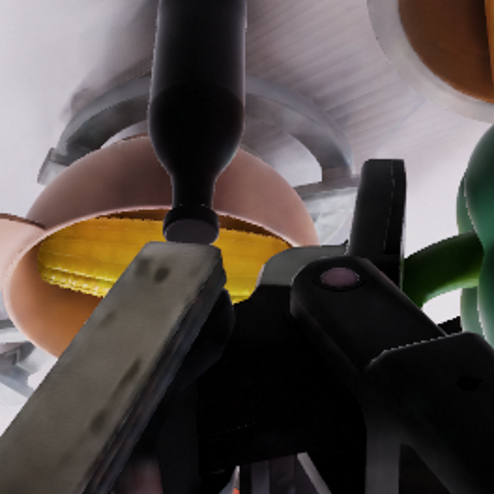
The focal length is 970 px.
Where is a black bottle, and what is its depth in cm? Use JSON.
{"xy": [214, 75], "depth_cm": 31.7}
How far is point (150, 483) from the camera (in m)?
0.10
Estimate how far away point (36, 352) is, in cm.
51.0
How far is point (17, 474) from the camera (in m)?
0.08
